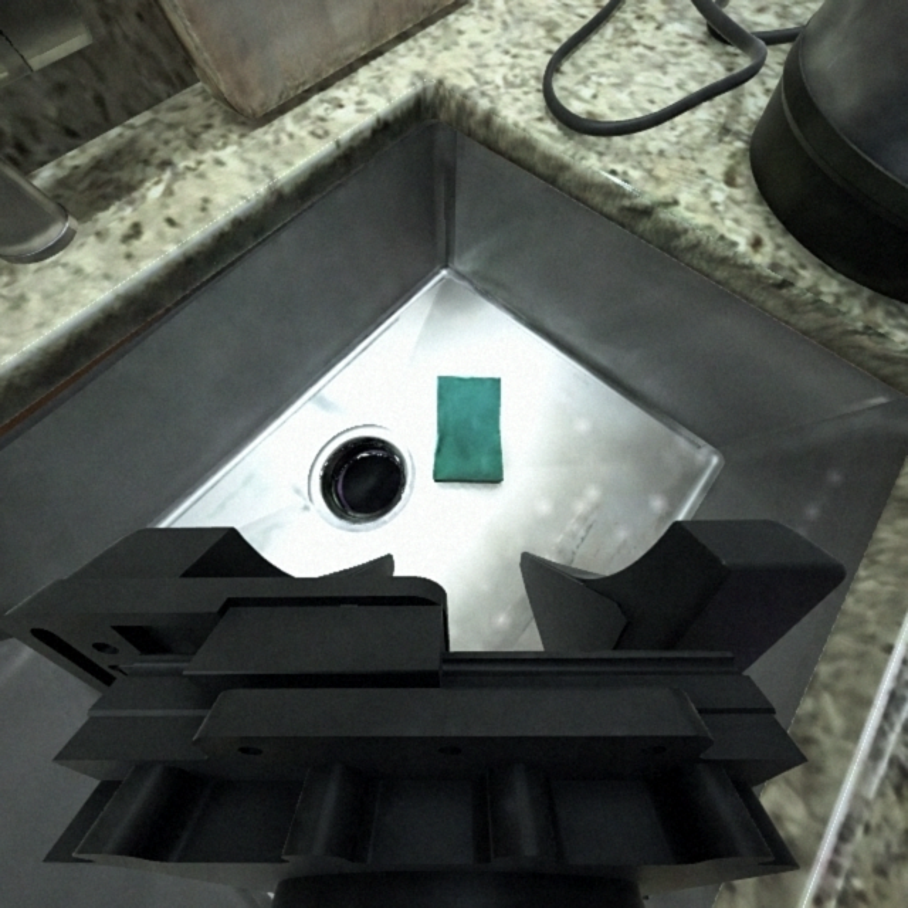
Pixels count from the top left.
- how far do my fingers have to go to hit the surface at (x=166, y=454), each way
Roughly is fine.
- 24 cm left, 2 cm up and 9 cm forward
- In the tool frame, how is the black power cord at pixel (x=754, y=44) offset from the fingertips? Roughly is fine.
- 20 cm right, 28 cm up and 19 cm forward
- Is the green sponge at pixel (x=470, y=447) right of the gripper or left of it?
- right
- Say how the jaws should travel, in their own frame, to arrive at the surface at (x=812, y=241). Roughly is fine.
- 21 cm right, 16 cm up and 10 cm forward
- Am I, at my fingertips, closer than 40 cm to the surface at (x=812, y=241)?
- yes
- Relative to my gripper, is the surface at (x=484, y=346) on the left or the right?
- right
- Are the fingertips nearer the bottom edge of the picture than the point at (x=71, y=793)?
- no
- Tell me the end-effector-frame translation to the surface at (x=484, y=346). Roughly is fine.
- 3 cm right, 8 cm up and 24 cm forward
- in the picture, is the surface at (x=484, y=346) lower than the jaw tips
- no
